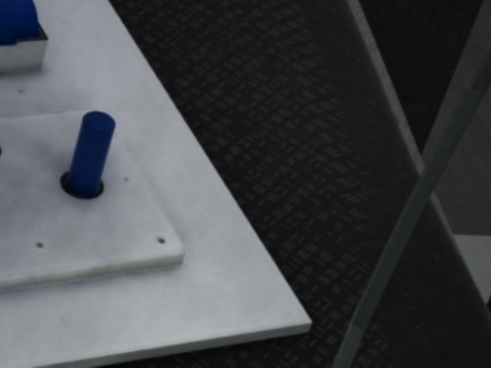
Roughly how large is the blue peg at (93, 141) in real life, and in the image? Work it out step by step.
Actual size ≈ 4.4 cm
Endpoints: (80, 194), (101, 111)
Apparent size = √((101 - 80)² + (194 - 111)²) = 86 px
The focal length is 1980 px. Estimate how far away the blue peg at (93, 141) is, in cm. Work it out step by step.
Depth = focal length × actual size / apparent size = 1980 × 4.4 / 86 = 101.3 cm
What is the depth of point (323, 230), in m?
1.006
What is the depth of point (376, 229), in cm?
101.6
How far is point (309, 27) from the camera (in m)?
1.147
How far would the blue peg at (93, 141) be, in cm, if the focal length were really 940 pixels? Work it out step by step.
Depth = focal length × actual size / apparent size = 940 × 4.4 / 86 = 48.1 cm
